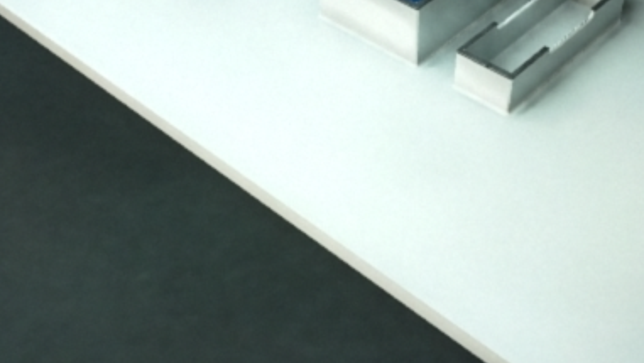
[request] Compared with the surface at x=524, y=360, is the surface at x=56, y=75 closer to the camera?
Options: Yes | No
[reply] No
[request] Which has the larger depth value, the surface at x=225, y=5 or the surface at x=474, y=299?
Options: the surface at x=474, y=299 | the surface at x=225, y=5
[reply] the surface at x=225, y=5
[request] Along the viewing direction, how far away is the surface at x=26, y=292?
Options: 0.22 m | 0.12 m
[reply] 0.22 m
